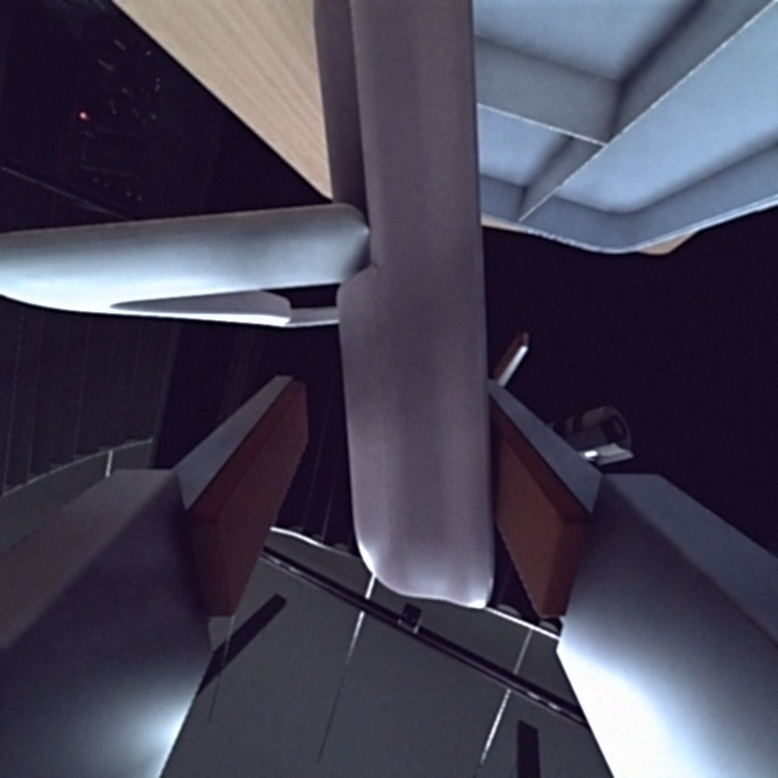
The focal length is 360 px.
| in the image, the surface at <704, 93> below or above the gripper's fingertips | above |
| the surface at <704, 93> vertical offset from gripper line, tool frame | 96 mm up |
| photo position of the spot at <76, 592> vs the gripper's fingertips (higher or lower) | lower |
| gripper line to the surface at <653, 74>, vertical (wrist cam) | 97 mm up |
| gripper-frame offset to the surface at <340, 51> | 8 mm left, 71 mm up and 7 mm forward |
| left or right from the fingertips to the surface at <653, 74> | right |
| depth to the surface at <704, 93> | 140 mm |
